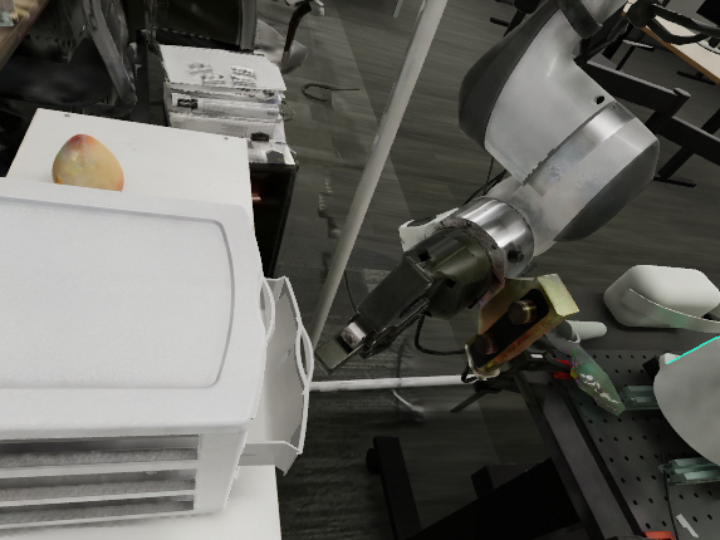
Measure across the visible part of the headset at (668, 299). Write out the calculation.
Real size ≈ 10.3 cm
Opposite edges: (666, 327), (671, 267)
Apparent size = sqrt((671 - 666)^2 + (327 - 267)^2) = 60 px
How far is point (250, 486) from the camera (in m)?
0.38
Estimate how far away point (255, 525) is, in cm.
35.9
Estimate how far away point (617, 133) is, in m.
0.34
